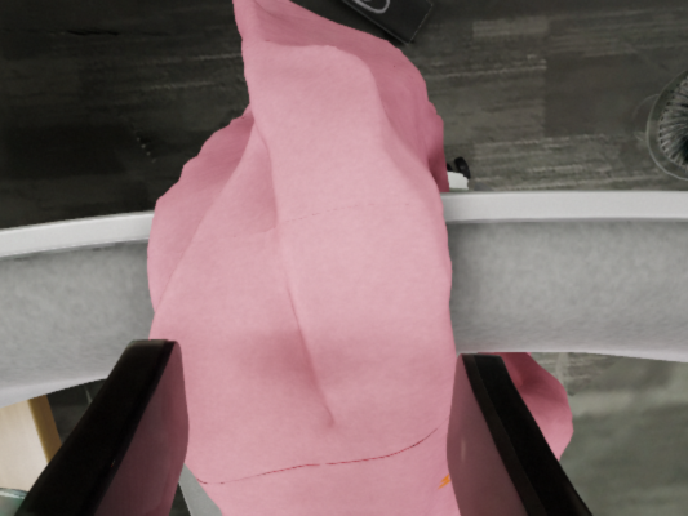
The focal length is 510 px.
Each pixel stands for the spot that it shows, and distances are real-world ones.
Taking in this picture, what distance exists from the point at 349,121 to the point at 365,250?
0.090 feet

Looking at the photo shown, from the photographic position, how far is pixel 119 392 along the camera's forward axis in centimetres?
6.5

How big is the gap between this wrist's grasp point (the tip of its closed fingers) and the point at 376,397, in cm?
2.2

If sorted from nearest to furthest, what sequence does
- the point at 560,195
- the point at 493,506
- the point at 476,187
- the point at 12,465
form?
the point at 493,506
the point at 560,195
the point at 12,465
the point at 476,187

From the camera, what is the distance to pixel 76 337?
133 millimetres

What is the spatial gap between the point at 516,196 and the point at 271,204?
0.193 feet

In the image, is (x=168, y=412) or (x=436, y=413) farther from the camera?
(x=436, y=413)

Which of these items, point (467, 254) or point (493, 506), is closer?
point (493, 506)

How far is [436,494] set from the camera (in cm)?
12.5

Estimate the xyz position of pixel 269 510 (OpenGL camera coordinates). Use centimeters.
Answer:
(-1.8, -5.9, -11.9)

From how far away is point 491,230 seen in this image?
0.127 metres

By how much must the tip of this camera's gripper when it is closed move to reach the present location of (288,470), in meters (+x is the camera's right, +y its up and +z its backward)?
(-0.008, -0.024, -0.025)

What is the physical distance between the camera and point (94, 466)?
2.15 inches

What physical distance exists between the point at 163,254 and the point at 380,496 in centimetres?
7.2

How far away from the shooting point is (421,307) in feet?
0.345

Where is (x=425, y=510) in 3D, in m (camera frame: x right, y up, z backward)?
(0.019, -0.060, -0.123)

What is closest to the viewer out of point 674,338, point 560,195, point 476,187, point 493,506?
point 493,506

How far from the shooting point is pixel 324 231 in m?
0.102

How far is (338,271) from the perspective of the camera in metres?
0.102

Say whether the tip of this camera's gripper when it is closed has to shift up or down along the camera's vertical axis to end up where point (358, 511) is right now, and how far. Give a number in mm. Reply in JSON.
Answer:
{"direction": "down", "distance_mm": 35}

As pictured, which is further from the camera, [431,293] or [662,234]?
[662,234]

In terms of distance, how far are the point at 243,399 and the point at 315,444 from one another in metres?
0.019

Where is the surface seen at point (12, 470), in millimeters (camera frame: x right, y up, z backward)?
(-362, -231, -552)

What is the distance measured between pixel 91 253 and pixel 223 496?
0.219ft

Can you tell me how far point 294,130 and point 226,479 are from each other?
0.253 ft

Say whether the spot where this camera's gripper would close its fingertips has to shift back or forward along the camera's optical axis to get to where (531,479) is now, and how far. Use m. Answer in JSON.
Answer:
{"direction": "back", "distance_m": 0.031}

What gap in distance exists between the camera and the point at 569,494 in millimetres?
54
